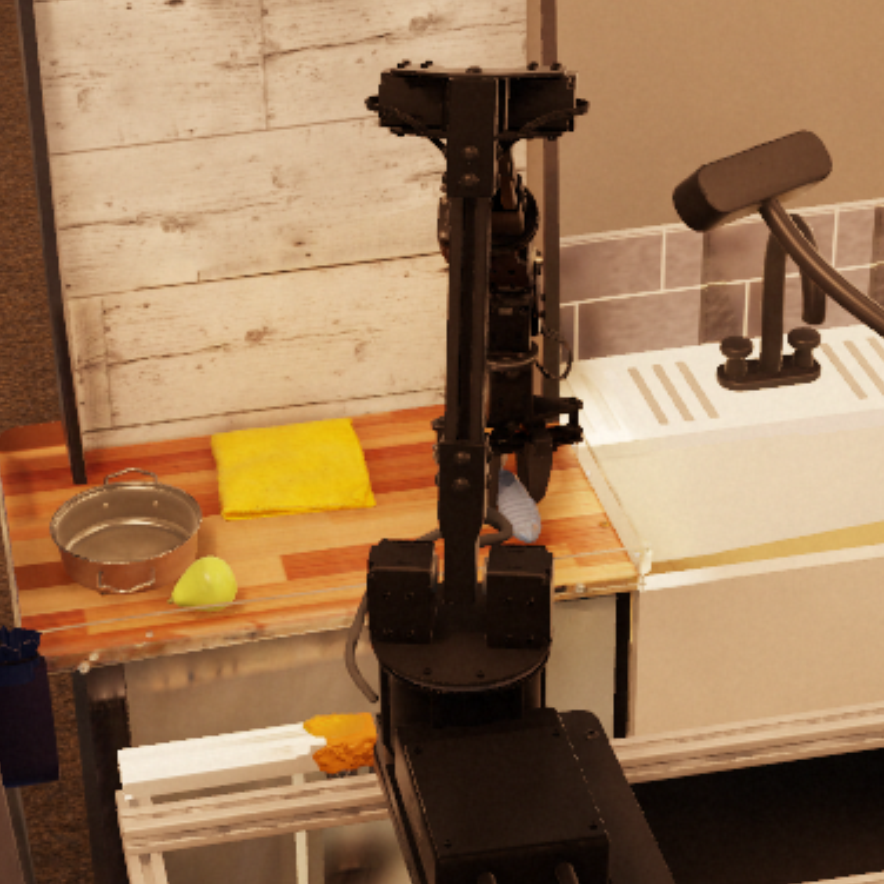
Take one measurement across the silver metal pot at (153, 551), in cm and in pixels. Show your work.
Real size ~ 9.8 cm
Edge pixels: (61, 559), (199, 506)
Size in the image = sqrt((199 - 61)**2 + (559 - 506)**2) = 148 px
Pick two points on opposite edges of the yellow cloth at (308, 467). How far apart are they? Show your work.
Real size ~ 10.2 cm
Edge pixels: (216, 479), (363, 461)
Size in the image = sqrt((363 - 216)**2 + (479 - 461)**2) = 148 px
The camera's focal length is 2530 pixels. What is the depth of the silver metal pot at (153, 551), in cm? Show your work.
Depth = focal length * real size / size in the image = 2530 * 9.8 / 148 = 167.5 cm
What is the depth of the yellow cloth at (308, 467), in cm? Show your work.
Depth = focal length * real size / size in the image = 2530 * 10.2 / 148 = 174.4 cm
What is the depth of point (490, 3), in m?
1.655
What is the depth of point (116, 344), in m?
1.739
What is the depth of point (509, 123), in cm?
130.4
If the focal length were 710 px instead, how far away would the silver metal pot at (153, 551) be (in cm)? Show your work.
Depth = focal length * real size / size in the image = 710 * 9.8 / 148 = 47.0 cm
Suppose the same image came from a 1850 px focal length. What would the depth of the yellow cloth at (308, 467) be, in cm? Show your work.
Depth = focal length * real size / size in the image = 1850 * 10.2 / 148 = 127.5 cm
